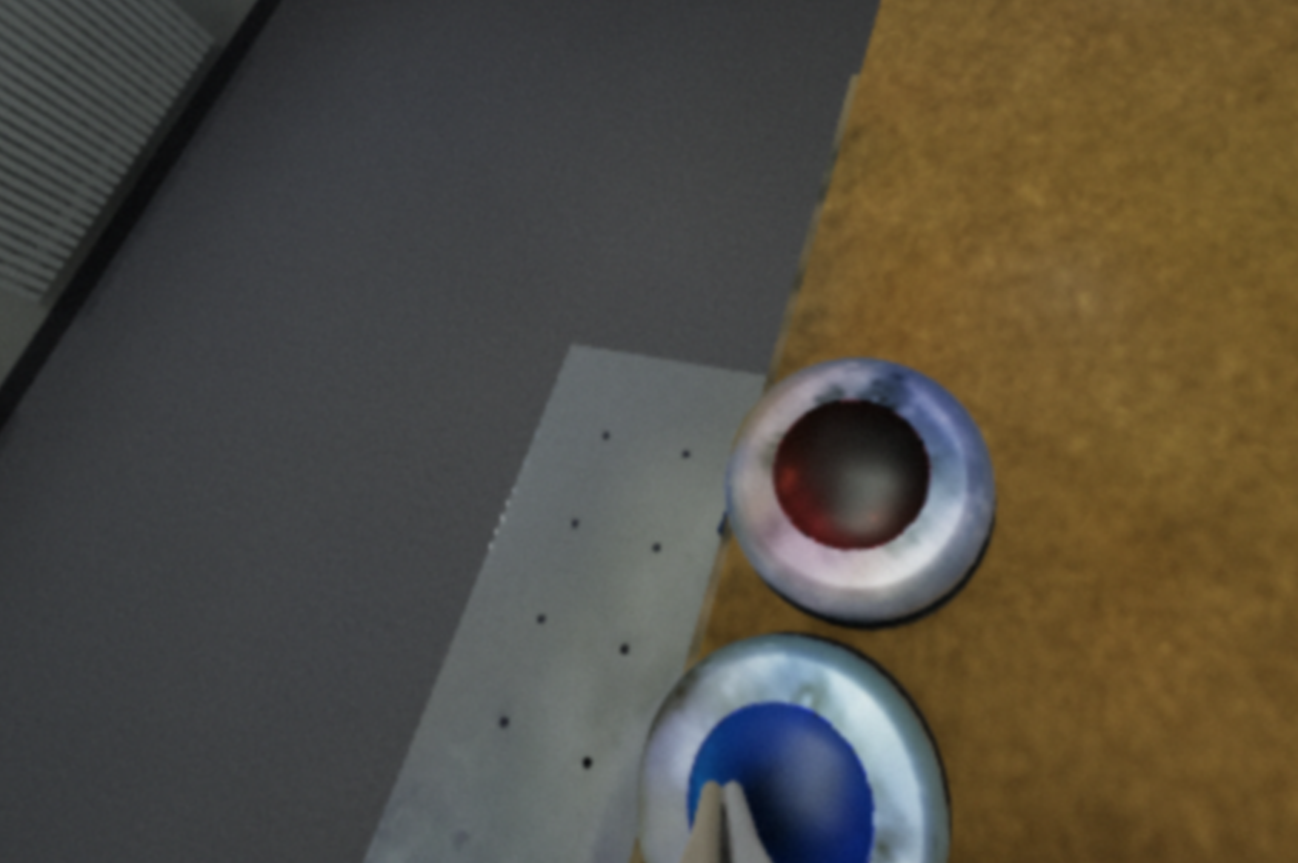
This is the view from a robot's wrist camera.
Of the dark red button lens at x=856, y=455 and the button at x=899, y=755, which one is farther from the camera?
dark red button lens
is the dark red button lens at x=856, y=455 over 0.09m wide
nope
